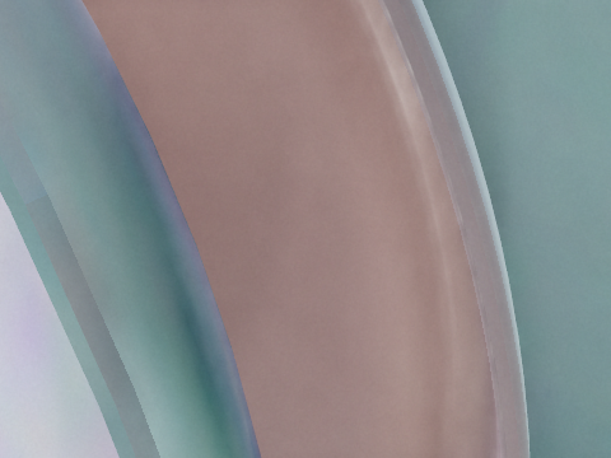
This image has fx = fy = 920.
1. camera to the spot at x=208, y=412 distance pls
The camera is 6.5 cm from the spot at x=208, y=412.
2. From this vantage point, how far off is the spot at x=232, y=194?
It's about 14.3 cm away.
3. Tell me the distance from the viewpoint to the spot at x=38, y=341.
Around 11.9 cm.
